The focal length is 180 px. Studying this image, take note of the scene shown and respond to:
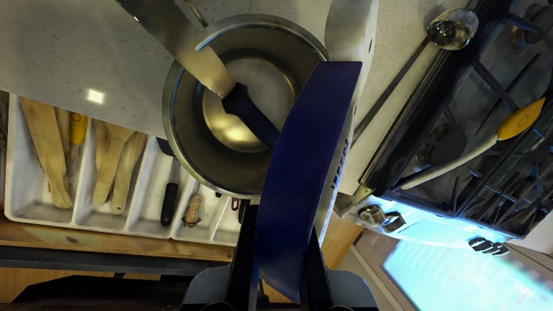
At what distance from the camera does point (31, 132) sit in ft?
0.98

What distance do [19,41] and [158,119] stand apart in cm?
13.6

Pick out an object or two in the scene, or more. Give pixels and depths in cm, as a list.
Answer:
- dark blue utensil (339,82): 6.3 cm
- straight spatula (179,45): 12.5 cm
- steel ladle (459,35): 27.4 cm
- black stove grate (428,115): 29.7 cm

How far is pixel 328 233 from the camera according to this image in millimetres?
1785

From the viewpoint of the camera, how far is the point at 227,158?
25.8cm

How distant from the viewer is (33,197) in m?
0.36

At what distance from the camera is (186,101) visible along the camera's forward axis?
19.2 cm

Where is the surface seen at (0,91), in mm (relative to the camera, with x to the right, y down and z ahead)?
(-444, -104, 283)

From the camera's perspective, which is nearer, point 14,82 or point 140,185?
point 14,82

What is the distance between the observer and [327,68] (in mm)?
68

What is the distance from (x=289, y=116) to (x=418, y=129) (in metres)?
0.34

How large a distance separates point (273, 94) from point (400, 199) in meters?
0.32

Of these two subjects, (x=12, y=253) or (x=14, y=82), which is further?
(x=12, y=253)

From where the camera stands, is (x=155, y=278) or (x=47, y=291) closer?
(x=47, y=291)

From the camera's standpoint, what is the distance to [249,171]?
0.24 m

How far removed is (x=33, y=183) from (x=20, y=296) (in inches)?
8.38

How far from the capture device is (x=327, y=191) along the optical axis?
0.09 meters

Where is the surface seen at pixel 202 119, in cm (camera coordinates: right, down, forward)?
(-10.3, -5.1, 24.5)
